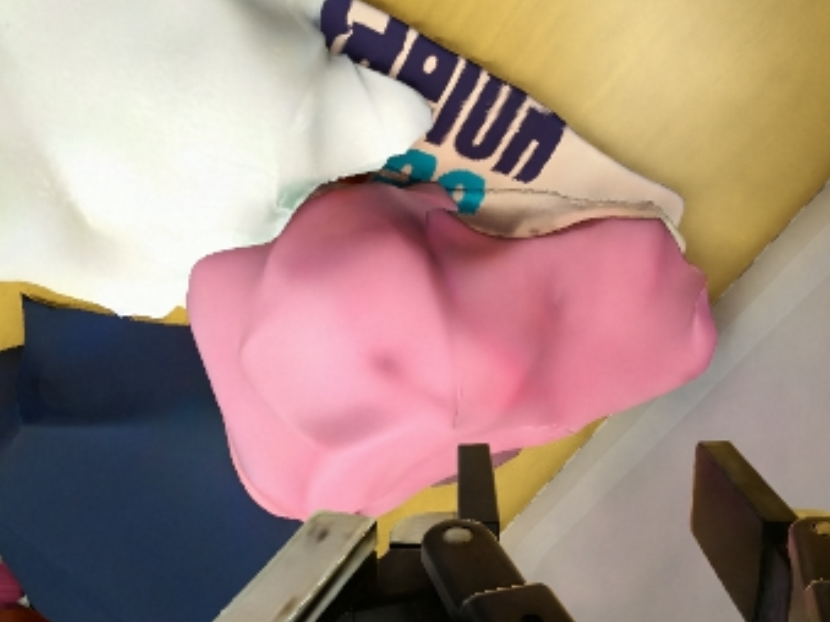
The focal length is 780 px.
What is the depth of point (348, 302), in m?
0.30
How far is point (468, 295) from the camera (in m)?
0.32
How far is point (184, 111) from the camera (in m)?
0.28
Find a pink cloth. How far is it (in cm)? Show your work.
Position in the image: (368, 407)
Endpoints: (220, 408), (665, 224)
Apparent size = √((665 − 220)² + (408 − 224)²) = 482 px
True size ≈ 21.1 cm
Distance from the camera = focal length × true size ÷ apparent size = 780 × 21.1 ÷ 482 = 34.1 cm
